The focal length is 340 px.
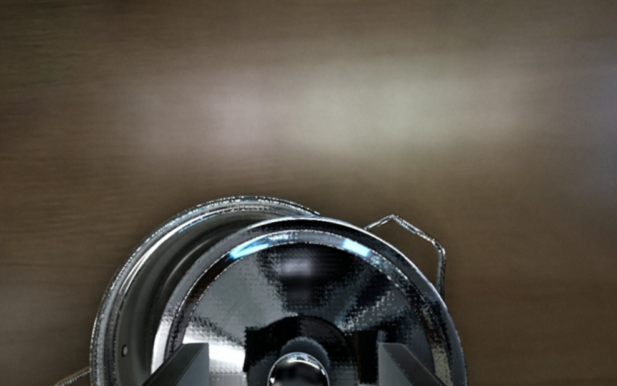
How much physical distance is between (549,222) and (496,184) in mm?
26

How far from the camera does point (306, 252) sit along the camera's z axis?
0.370 feet

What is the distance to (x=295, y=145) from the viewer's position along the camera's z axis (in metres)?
0.147

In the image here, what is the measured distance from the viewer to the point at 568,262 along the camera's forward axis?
146mm

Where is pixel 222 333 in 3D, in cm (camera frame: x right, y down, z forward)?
(-2.8, 4.6, 11.0)

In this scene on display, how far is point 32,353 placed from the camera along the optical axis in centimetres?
13.2

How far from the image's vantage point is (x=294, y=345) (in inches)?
4.18

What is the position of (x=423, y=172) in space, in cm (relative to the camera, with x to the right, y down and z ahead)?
(4.8, -0.9, 14.8)

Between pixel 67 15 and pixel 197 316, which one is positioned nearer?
pixel 197 316

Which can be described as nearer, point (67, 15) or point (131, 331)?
point (131, 331)

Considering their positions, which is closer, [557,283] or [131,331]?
[131,331]

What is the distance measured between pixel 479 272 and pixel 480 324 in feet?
0.068

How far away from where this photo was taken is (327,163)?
147 millimetres

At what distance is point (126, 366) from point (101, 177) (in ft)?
0.250

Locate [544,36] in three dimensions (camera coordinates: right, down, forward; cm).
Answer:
(10.4, -6.9, 15.8)

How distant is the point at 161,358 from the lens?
0.108 metres

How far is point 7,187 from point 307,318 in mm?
139

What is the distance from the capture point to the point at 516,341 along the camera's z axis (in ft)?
0.465

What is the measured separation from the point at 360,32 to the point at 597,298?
148mm

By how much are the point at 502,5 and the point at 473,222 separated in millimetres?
99

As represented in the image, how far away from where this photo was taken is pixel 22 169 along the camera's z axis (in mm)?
141
